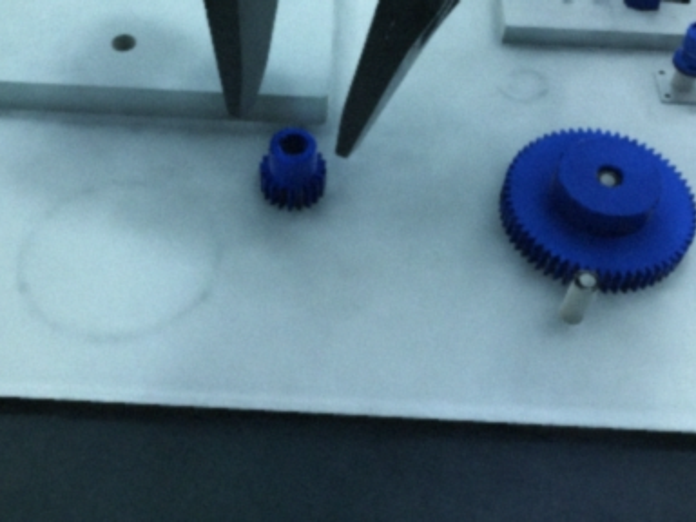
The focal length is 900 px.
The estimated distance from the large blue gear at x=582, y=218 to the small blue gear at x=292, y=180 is 92 mm.
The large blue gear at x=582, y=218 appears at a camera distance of 281 mm.
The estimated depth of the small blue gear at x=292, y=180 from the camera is 289 mm.
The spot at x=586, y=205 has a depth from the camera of 278 mm.
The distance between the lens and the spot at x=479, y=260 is 289 mm.
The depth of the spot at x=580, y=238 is 284 mm.
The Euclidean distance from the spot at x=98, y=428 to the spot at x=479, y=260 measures 128 mm.
